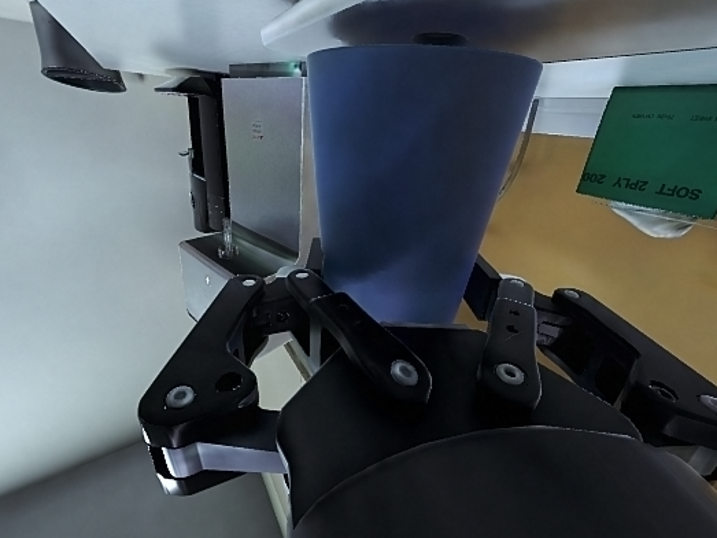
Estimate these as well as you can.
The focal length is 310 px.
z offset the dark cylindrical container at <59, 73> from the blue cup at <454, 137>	61.8 centimeters
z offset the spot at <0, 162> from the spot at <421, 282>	82.3 centimeters
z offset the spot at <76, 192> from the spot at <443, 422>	101.1 centimeters
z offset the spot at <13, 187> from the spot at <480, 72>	90.4 centimeters
